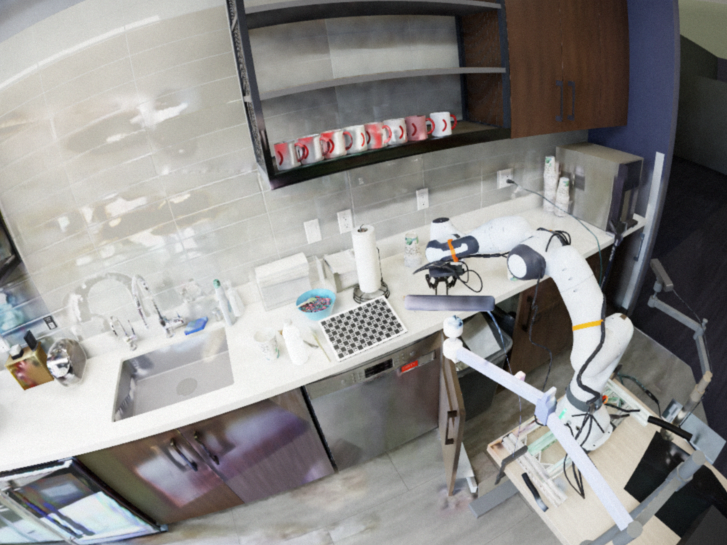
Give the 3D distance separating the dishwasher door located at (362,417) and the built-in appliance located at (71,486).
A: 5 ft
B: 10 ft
A
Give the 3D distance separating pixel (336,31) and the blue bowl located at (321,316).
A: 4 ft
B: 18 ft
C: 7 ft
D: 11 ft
A
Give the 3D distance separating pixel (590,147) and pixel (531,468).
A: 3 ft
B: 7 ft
B
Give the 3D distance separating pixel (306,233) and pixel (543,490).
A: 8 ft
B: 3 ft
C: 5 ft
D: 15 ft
C
